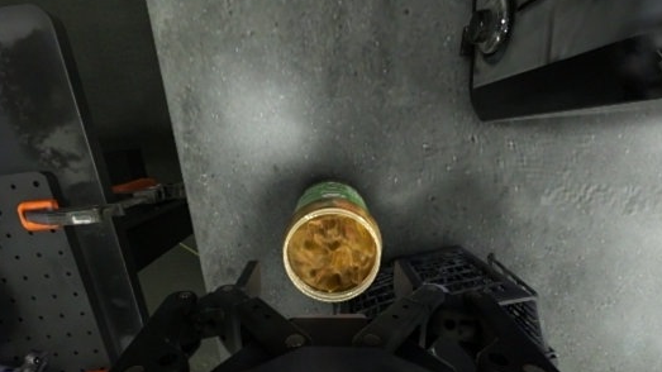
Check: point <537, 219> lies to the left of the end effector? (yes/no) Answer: no
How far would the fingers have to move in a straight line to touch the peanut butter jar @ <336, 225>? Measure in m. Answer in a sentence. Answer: The gap between the jaw tips and the peanut butter jar @ <336, 225> is about 0.031 metres.
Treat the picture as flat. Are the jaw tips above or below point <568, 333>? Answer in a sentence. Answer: The jaw tips appear above point <568, 333> in the picture.
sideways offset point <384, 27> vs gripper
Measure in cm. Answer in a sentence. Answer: The horizontal offset in the image from the tool tip to point <384, 27> is 5.4 centimetres right.
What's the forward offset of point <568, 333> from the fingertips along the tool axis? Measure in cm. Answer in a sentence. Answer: The approach depth from the fingertips to point <568, 333> is about 11.8 centimetres.
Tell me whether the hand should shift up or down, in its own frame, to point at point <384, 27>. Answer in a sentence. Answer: In the end effector's frame, the vertical direction toward point <384, 27> is up.
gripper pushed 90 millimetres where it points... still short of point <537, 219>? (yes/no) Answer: yes
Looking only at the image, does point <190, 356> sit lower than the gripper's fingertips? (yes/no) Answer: Yes.
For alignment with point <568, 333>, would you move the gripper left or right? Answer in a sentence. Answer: Horizontally, point <568, 333> is offset from the gripper to the right.
